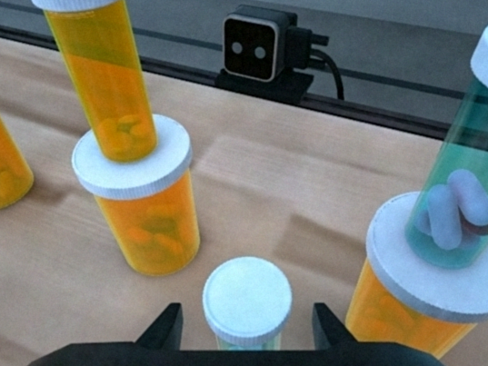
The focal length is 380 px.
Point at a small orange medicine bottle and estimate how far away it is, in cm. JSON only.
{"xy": [100, 31], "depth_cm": 10.7}
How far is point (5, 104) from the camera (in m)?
0.29
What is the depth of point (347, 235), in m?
0.20
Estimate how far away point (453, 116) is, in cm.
163.7
